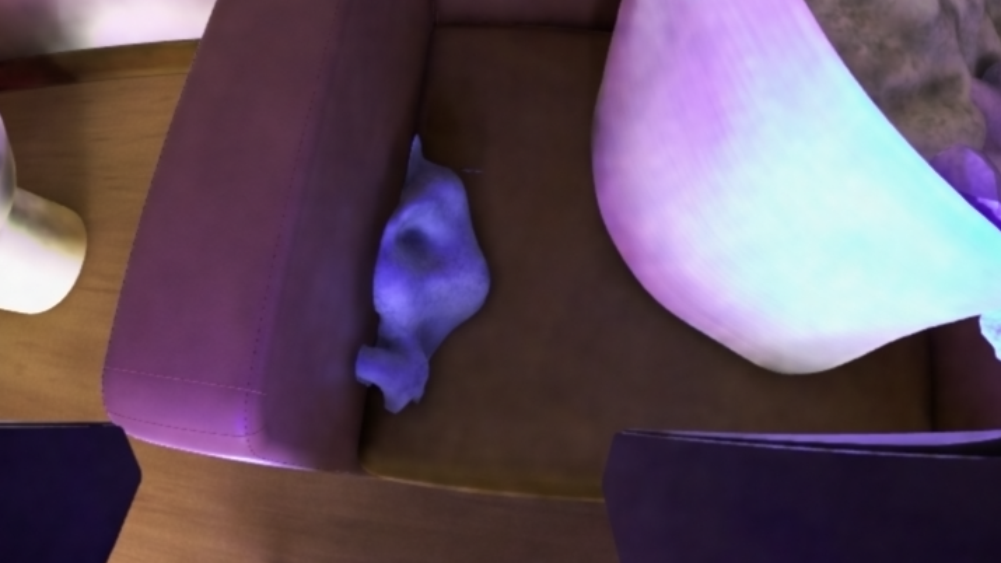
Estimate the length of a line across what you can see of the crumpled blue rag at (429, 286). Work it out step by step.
Physical span ≈ 19.9 cm
Edge pixels: (398, 411), (457, 175)
Span in pixels = √((457 - 398)² + (411 - 175)²) = 243 px
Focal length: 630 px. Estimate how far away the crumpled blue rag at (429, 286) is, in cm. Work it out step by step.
Distance from the camera = focal length · physical span / span in pixels = 630 · 19.9 / 243 = 51.6 cm
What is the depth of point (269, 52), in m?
0.351
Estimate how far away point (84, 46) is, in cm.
114.4
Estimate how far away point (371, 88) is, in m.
0.440
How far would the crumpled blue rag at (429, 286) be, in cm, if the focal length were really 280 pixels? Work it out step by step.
Distance from the camera = focal length · physical span / span in pixels = 280 · 19.9 / 243 = 22.9 cm
